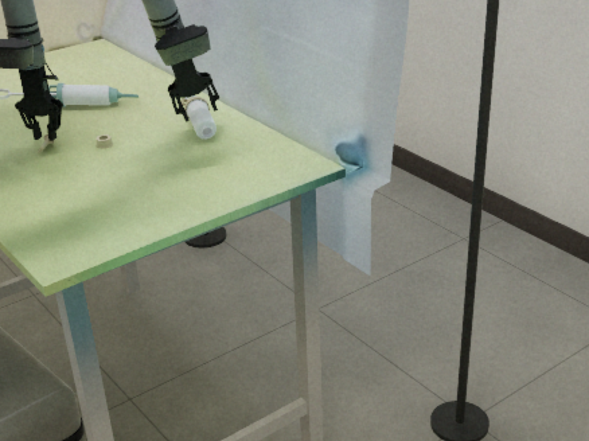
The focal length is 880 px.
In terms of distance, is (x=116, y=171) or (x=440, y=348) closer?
(x=116, y=171)

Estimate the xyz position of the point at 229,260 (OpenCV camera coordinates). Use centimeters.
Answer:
(-20.4, 12.5, 277.9)

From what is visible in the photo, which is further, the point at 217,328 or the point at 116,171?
the point at 217,328

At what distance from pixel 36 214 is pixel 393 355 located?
1.121 metres

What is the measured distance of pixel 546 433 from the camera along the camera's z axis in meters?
2.059

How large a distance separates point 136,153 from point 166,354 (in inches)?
31.64

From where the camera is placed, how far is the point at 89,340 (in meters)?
1.502

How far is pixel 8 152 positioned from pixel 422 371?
3.784 ft

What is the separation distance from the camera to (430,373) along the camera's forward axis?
2.267 metres

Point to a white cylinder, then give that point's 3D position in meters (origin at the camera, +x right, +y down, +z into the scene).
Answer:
[202,118], at (-0.183, -0.202, 1.777)

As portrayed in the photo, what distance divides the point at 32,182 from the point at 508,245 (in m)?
1.633

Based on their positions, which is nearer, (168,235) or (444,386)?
(168,235)

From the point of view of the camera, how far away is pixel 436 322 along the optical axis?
2.456 meters

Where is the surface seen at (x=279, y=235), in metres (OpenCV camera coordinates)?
(-0.050, 0.051, 2.895)

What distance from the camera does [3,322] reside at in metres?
2.541

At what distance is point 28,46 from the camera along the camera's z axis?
158.6 centimetres

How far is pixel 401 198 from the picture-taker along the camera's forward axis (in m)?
3.085

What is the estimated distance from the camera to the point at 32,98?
173.1 cm
